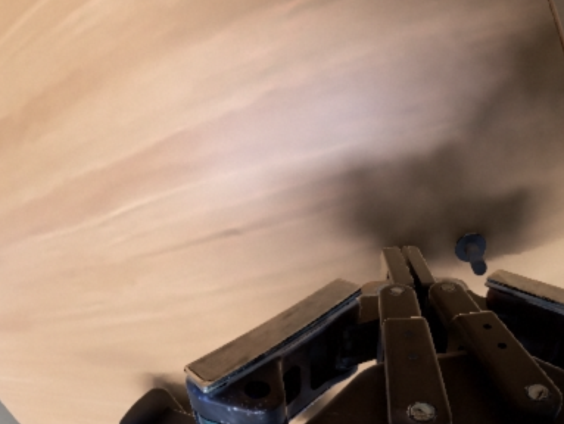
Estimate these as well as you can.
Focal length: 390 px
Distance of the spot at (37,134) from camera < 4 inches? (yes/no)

No

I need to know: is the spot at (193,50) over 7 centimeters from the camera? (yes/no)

Yes

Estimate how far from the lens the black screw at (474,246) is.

0.159 meters

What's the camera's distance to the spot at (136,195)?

0.195 meters

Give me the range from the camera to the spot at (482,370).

0.078 meters

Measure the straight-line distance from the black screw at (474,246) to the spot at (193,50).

0.151 meters

